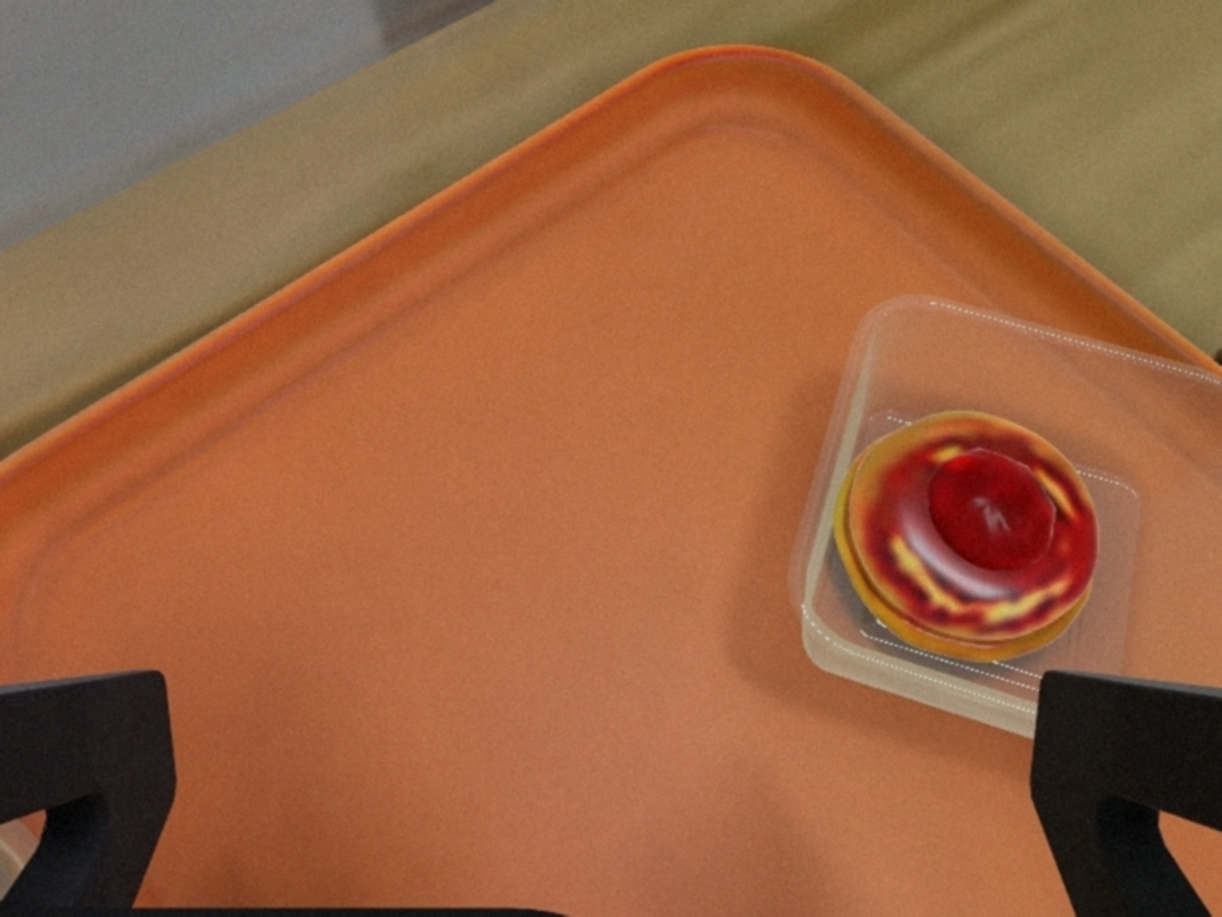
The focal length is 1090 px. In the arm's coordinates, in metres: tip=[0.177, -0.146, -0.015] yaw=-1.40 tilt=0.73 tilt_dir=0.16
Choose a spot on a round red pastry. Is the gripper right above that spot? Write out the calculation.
Round red pastry: at (944, 564)
Going straight down, the gripper lands at: (602, 837)
Error right in the image ≈ 0.056 m
Error up in the image ≈ 0.040 m
Image right, in the arm's axes = (cos(yaw), sin(yaw)) = (cos(-1.40), sin(-1.40)) = (0.170, -0.985)
Image up, in the arm's axes = (-sin(yaw), cos(yaw)) = (0.985, 0.170)
Move = error right × image right + error up × image up = 0.056 × (0.170, -0.985) + 0.040 × (0.985, 0.170) = (0.049, -0.048) m
Target = tip + move = (0.177, -0.146) + (0.049, -0.048) = (0.226, -0.194) m
Length of the move = √(0.049² + (-0.048)²) = 0.069 m
Lined up (within 0.02 m)? 0.069 ≥ 0.02, so no
